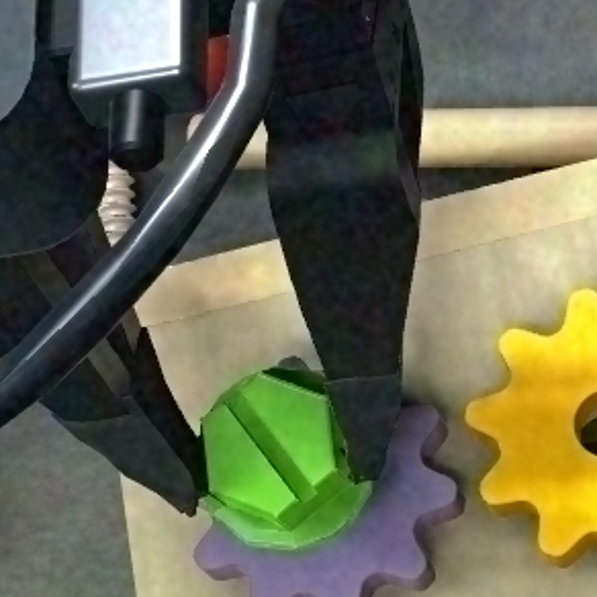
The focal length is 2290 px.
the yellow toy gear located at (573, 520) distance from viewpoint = 0.422 m
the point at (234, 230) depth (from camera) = 0.614 m
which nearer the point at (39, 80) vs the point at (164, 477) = The point at (39, 80)
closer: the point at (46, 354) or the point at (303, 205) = The point at (46, 354)
